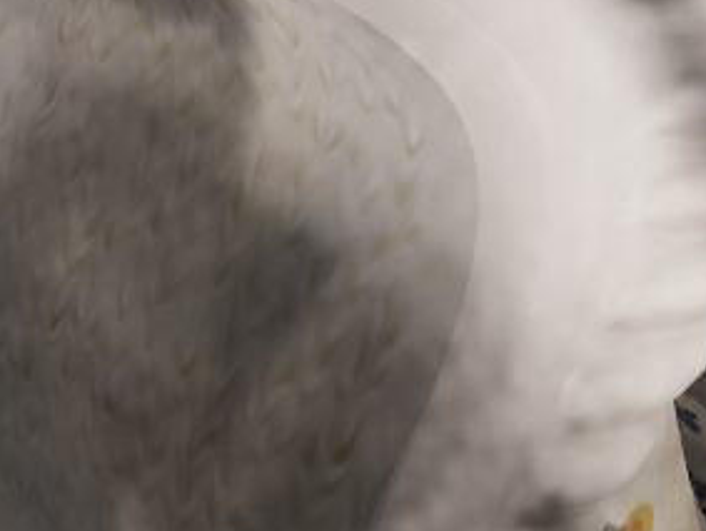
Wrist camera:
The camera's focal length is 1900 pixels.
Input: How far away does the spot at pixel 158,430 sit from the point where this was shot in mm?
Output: 111 mm
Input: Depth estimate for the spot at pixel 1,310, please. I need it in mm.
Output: 129 mm
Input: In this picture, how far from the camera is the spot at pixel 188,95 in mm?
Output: 116 mm
